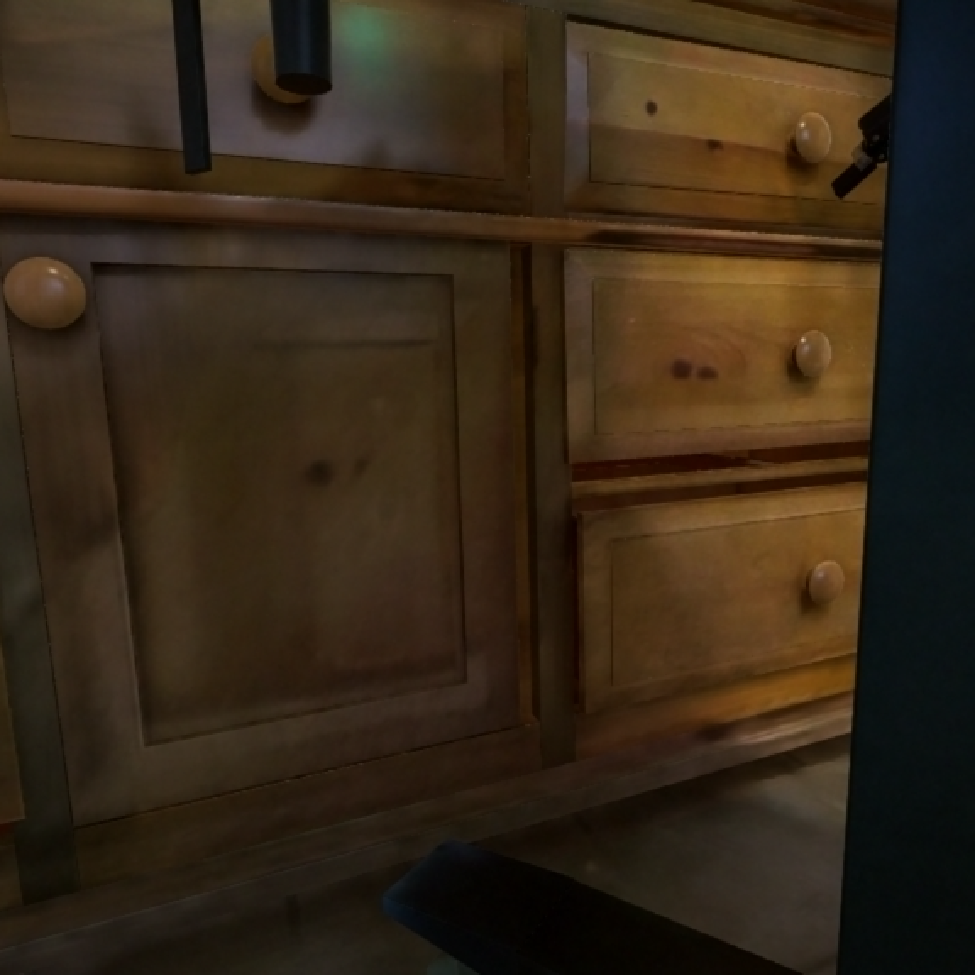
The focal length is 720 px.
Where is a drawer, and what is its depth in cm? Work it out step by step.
Pixel: (743, 319)
Opposite edges: (720, 257), (720, 451)
Size in pixels = 451 - 257 = 194 px
True size ~ 18.7 cm
Distance from the camera = focal length * true size / size in pixels = 720 * 18.7 / 194 = 69.4 cm
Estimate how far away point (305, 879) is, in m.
0.580
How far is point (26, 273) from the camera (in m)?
0.461
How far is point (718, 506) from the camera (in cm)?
68.4
